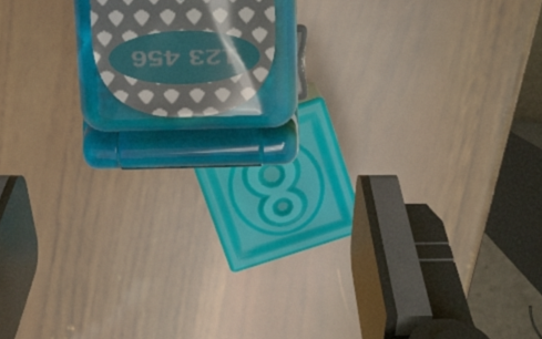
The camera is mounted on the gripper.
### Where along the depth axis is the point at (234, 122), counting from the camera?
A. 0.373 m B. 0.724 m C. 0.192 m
C

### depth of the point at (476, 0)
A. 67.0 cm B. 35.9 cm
B

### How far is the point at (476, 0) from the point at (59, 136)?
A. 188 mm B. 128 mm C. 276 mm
A

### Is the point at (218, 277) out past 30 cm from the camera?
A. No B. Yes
B

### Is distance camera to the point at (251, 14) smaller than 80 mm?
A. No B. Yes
A

